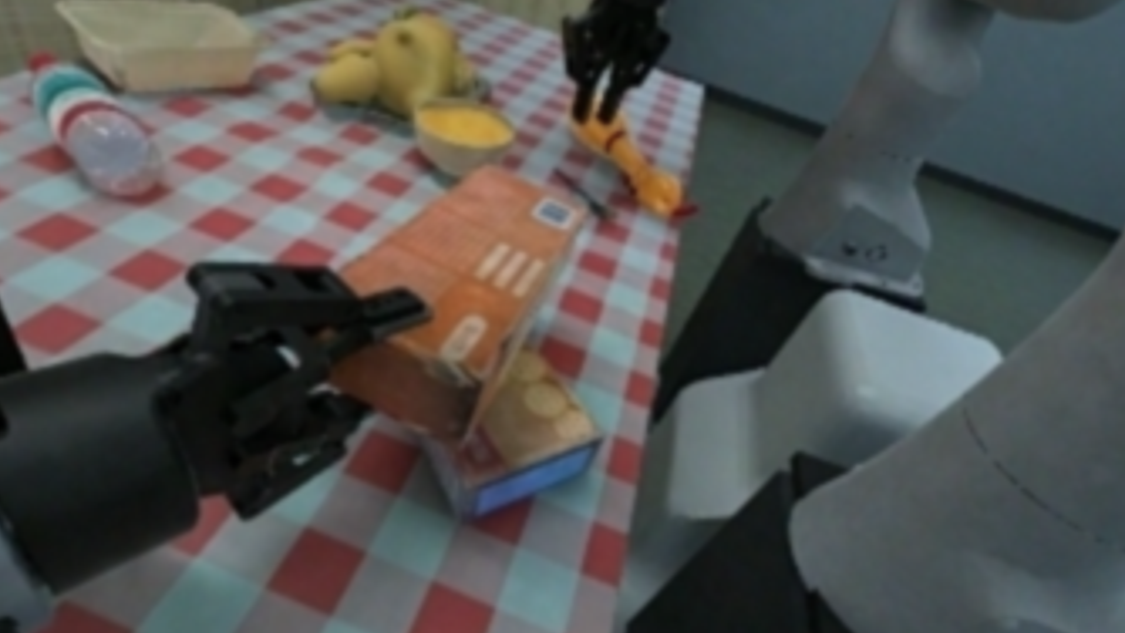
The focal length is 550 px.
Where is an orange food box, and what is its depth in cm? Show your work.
Location: (466, 274)
Opposite edges: (371, 249), (525, 335)
Size in the image = sqrt((525 - 371)**2 + (335 - 249)**2) = 176 px
Physical size ~ 9.6 cm
Depth = focal length * physical size / size in the image = 550 * 9.6 / 176 = 30.0 cm
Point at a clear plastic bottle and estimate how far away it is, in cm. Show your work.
Location: (65, 85)
Opposite edges: (42, 67), (145, 191)
Size in the image = sqrt((145 - 42)**2 + (191 - 67)**2) = 161 px
Physical size ~ 14.6 cm
Depth = focal length * physical size / size in the image = 550 * 14.6 / 161 = 49.9 cm
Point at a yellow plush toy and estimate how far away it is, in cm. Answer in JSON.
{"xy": [426, 55], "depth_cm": 66.2}
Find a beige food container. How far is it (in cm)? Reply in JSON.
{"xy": [136, 52], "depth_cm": 56.3}
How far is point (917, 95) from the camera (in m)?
0.562
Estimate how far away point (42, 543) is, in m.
0.161
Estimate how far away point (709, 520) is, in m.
0.624
